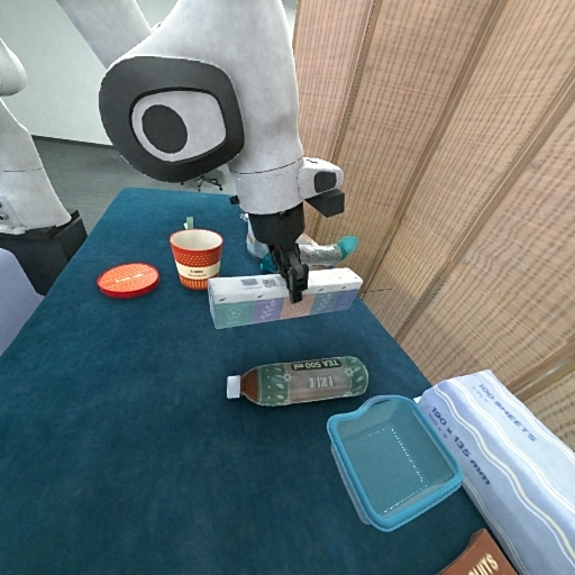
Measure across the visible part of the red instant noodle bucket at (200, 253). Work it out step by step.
Physical span: about 14.7 cm
Edges: (195, 229), (195, 289)
Span in the image = 289 - 229 = 60 px
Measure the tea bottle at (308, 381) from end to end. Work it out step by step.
Physical span: about 20.2 cm
Edges: (240, 388), (368, 375)
Span in the image = sqrt((368 - 240)^2 + (388 - 375)^2) = 129 px
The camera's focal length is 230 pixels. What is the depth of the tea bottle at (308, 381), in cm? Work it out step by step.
Distance from the camera = focal length * physical span / span in the image = 230 * 20.2 / 129 = 36.0 cm
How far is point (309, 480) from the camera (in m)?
0.300
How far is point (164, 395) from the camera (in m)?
0.353
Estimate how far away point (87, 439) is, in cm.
29.5
